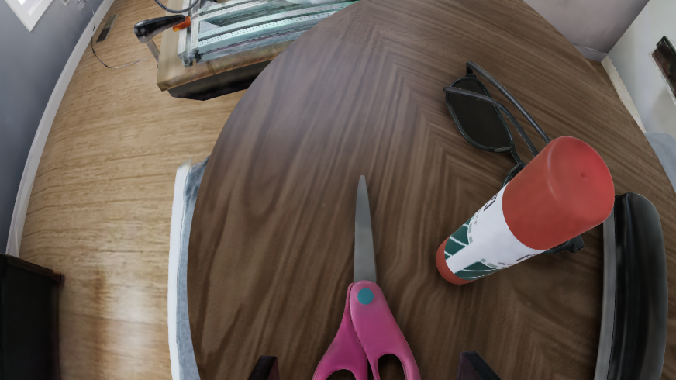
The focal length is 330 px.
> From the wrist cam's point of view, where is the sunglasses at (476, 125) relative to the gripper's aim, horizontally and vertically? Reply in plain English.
Aligning the claw with the sunglasses in the end effector's frame takes 3.1 inches to the right and 4.6 inches up.
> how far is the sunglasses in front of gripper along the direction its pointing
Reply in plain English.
The forward offset of the sunglasses from the gripper's fingertips along the gripper's pointing direction is 3.2 inches.
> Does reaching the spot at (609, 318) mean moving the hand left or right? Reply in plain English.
To reach the spot at (609, 318), the hand has to go right.
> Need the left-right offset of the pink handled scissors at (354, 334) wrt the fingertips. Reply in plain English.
I need to move sideways to line up with the pink handled scissors, and the move is 0.2 inches to the left.
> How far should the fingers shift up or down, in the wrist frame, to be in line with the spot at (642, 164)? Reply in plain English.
The TCP, moving up or down in the tool frame to center on the spot at (642, 164), needs to go 3.9 inches up.
